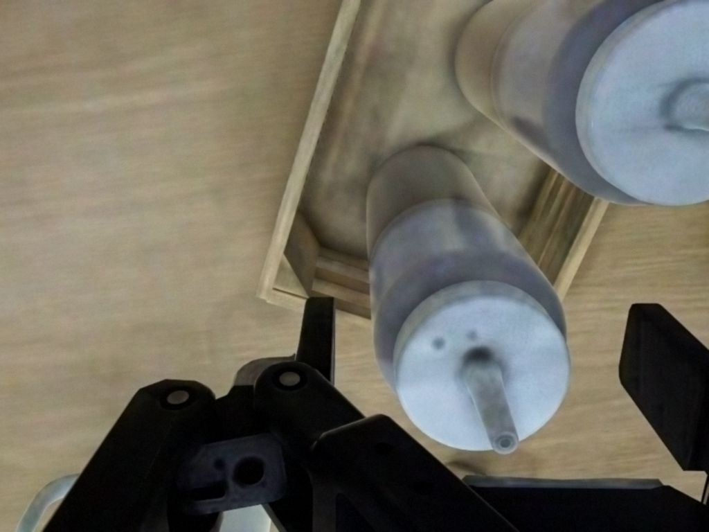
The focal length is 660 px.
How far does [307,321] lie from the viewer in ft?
0.470

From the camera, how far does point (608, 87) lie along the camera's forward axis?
0.126m

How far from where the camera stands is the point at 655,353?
0.478ft

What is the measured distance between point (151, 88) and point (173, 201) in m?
0.049

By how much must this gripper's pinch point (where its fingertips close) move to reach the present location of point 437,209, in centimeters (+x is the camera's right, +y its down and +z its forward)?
(-0.7, -3.0, 2.1)

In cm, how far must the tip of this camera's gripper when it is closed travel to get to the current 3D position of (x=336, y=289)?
10.8

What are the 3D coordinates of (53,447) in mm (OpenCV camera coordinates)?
(-156, 94, 342)

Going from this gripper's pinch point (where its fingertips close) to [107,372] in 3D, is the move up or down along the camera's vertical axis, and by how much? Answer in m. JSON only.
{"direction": "down", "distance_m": 0.039}

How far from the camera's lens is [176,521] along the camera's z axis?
0.376 feet

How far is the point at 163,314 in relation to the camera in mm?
315

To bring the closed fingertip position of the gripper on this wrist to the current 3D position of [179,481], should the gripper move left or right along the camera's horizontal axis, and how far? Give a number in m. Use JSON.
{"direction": "left", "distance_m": 0.060}

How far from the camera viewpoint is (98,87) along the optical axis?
0.913 feet

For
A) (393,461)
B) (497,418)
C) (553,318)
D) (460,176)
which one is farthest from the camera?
(460,176)

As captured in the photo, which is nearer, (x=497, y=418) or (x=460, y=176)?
(x=497, y=418)

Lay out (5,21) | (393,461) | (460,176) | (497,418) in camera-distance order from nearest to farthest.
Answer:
(393,461)
(497,418)
(460,176)
(5,21)

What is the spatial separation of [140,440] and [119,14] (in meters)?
0.221

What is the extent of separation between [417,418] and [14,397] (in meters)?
0.260

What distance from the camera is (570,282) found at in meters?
0.245

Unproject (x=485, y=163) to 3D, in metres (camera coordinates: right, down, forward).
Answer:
(0.057, -0.044, 0.286)

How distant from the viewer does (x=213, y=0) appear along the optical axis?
26.6 cm

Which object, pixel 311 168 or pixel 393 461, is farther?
pixel 311 168

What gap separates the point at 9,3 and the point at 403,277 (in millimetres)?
215

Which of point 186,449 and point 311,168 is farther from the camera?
point 311,168

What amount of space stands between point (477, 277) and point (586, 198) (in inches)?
4.22

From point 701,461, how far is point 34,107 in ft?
0.904

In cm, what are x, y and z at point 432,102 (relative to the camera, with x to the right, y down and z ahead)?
(3.3, -6.8, 27.7)

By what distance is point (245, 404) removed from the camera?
118mm
